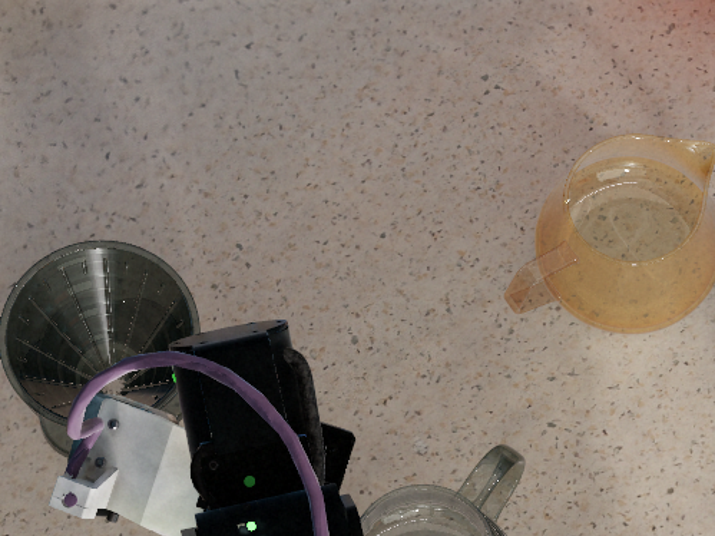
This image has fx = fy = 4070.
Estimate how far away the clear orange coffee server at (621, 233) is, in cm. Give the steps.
Real size ≈ 11.0 cm
Opposite edges: (602, 331), (641, 134)
Size in the image = √((641 − 602)² + (331 − 134)²) = 201 px
Depth = focal length × real size ÷ size in the image = 4070 × 11.0 ÷ 201 = 222.7 cm
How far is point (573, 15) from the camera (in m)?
2.30
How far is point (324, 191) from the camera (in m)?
2.26
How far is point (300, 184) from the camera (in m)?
2.26
